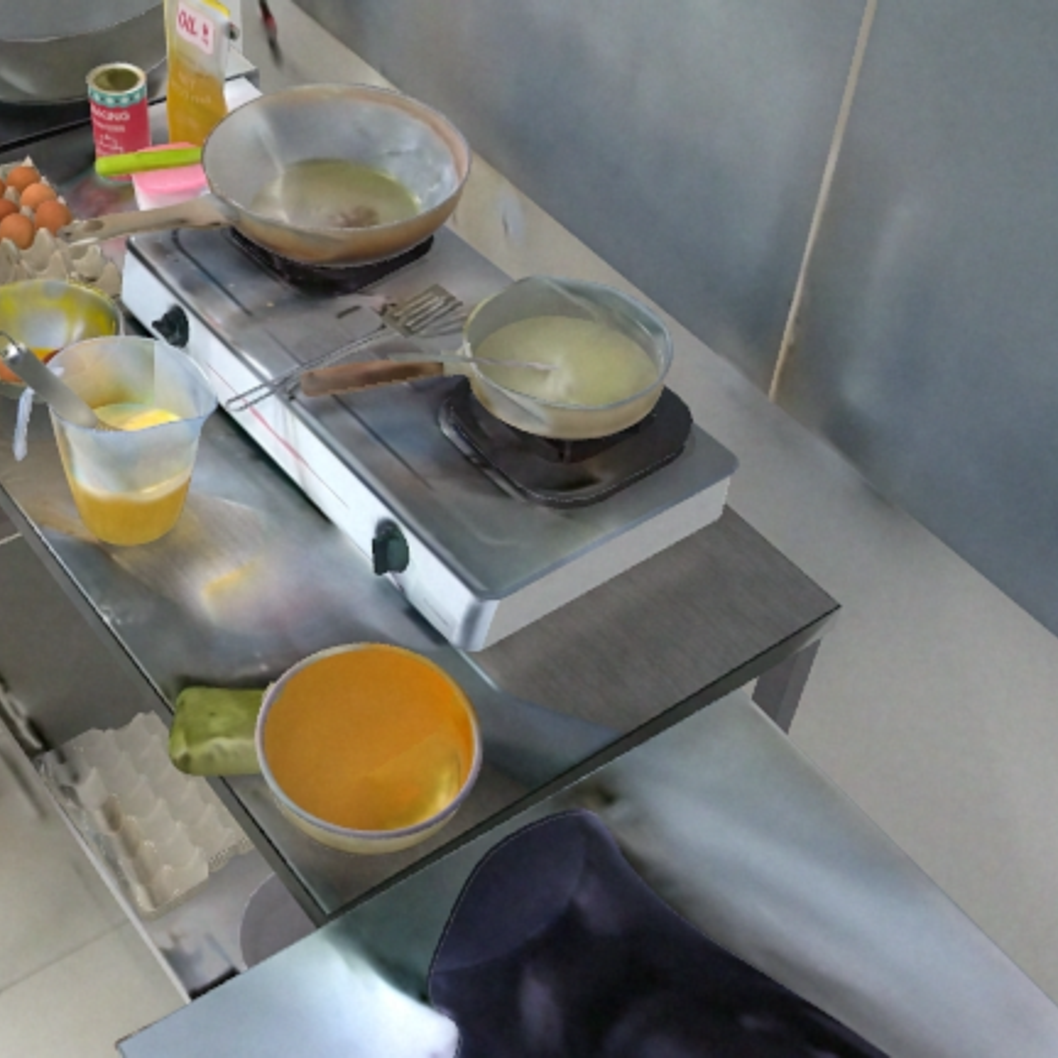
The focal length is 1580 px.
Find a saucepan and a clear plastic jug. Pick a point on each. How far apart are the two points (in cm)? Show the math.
Saucepan: pixel (628, 378), depth ≈ 158.2 cm
Clear plastic jug: pixel (128, 390), depth ≈ 165.8 cm
Offset across the image ≈ 51.5 cm
Depth offset = 165.8 − 158.2 = 7.6 cm
Total distance = √(offset across the image² + depth offset²) = √(51.5² + 7.6²) = 52.1 cm
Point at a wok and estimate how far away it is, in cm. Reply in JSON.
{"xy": [405, 182], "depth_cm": 188.2}
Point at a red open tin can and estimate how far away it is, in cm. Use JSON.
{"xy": [128, 94], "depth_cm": 199.4}
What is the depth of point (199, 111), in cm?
203.5
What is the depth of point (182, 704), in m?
1.497
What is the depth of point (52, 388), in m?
1.506
